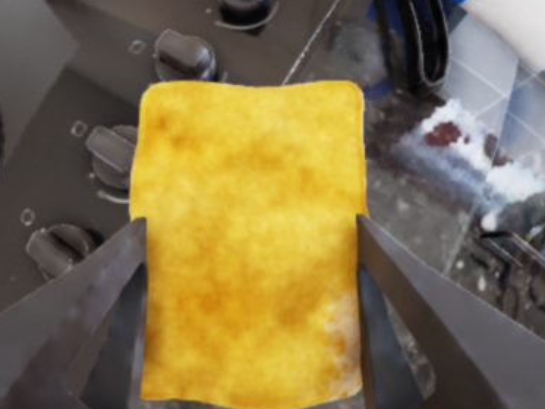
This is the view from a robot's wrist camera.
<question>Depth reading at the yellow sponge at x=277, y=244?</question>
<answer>About 100 mm from the camera.</answer>
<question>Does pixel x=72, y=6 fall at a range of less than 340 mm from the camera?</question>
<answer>yes</answer>
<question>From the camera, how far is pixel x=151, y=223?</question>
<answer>Looks like 99 mm.</answer>
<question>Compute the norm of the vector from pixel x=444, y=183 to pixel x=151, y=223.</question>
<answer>Best guess: 197 mm.</answer>
